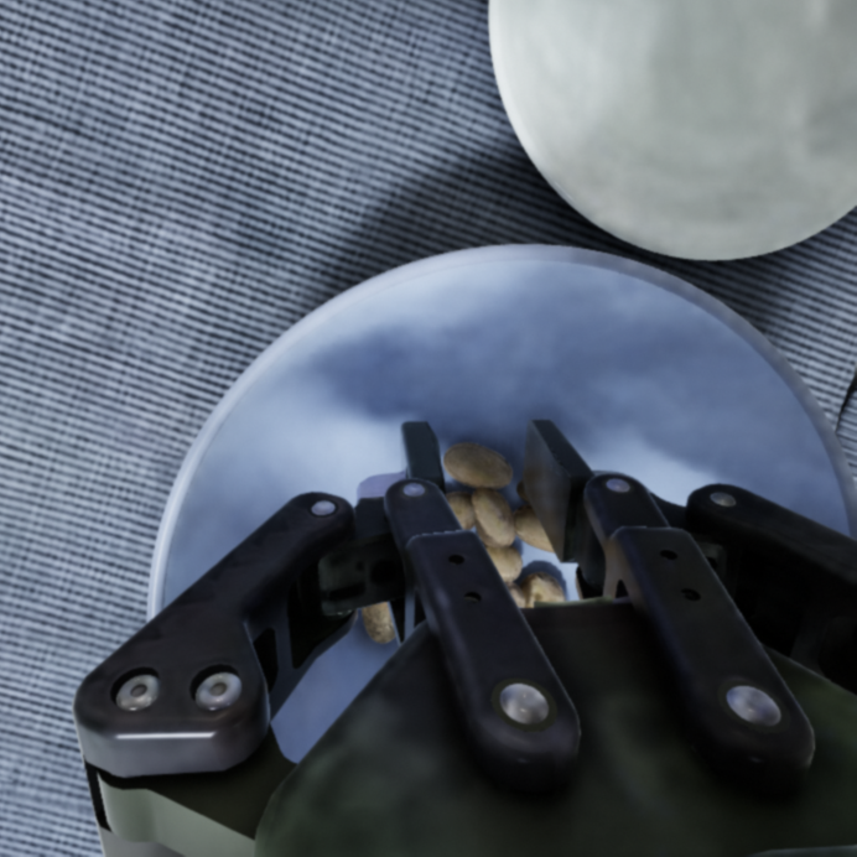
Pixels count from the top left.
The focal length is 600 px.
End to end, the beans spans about 0.9 inches.
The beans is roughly 0.5 inches across.
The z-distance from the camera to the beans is 7.1 inches.
